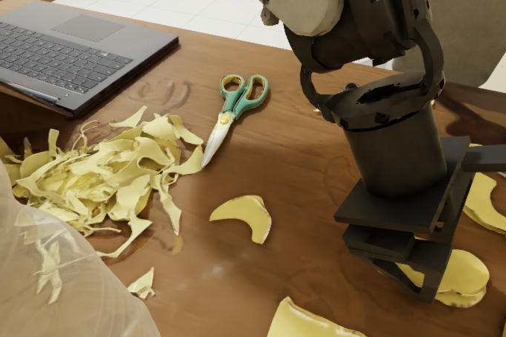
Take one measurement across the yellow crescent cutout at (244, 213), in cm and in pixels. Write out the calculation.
Real size ~ 5.5 cm
Edges: (223, 203), (270, 225)
Apparent size = sqrt((270 - 223)**2 + (225 - 203)**2) = 52 px
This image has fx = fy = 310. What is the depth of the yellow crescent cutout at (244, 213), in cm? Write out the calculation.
Distance from the camera = focal length * real size / apparent size = 310 * 5.5 / 52 = 32.8 cm
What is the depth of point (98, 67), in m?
0.457
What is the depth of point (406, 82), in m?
0.197
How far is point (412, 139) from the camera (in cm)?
18.5
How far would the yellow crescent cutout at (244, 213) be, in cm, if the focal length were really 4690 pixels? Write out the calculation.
Distance from the camera = focal length * real size / apparent size = 4690 * 5.5 / 52 = 496.1 cm
